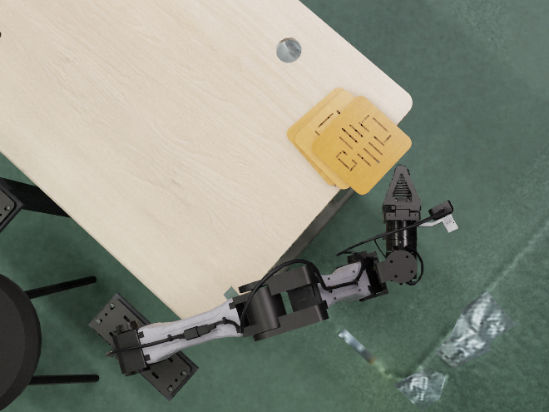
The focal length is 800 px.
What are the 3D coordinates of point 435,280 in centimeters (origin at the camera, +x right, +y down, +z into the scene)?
(42.8, 19.7, 210.6)

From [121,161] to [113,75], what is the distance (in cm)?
17.0

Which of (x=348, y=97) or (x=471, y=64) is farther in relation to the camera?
(x=471, y=64)

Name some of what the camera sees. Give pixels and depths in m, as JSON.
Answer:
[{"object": "wooden slotted board", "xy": [361, 106], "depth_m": 1.487}]

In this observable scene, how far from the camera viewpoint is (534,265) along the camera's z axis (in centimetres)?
207.7

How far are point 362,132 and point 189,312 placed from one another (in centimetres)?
46.6

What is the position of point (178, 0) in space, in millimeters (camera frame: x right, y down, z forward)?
(-186, -399, 1563)

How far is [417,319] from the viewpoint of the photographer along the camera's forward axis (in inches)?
82.77

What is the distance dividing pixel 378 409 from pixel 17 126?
115.0 cm

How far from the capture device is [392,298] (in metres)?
2.12

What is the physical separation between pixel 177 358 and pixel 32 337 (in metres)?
0.43

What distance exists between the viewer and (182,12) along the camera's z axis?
5.118 feet

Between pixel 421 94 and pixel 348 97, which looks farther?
pixel 421 94

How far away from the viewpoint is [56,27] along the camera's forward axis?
1590mm

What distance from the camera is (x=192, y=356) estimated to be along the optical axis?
2.17 meters

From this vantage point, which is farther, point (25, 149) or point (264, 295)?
point (25, 149)

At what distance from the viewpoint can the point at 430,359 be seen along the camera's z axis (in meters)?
2.09

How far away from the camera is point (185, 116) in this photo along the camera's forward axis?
1.54 m
